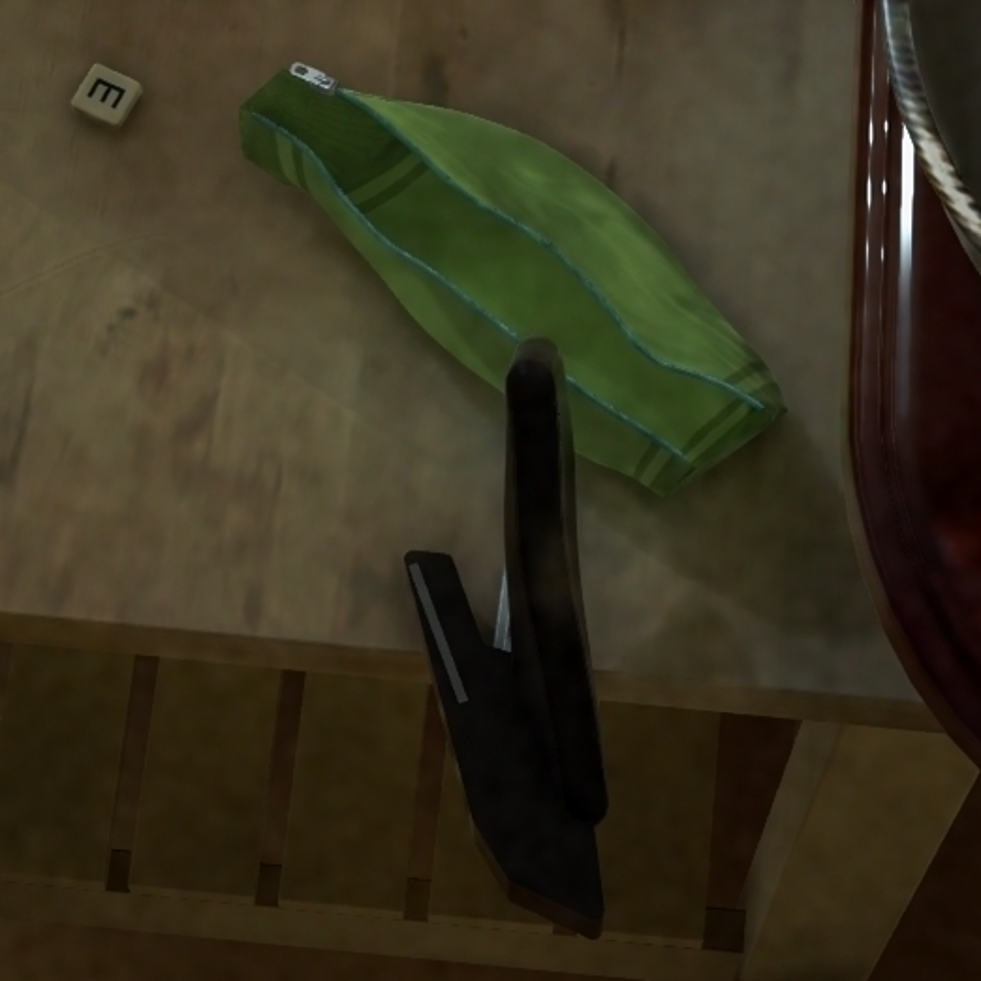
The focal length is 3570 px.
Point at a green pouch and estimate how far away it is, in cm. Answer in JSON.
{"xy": [453, 243], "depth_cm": 122.7}
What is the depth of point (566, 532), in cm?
110.8
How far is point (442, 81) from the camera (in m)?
1.251
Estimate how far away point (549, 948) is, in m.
1.795
